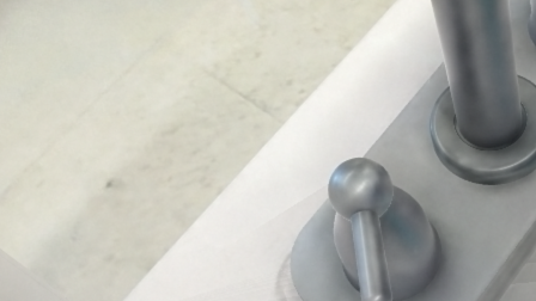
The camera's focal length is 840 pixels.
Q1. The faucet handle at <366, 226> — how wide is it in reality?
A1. 0.027 meters.

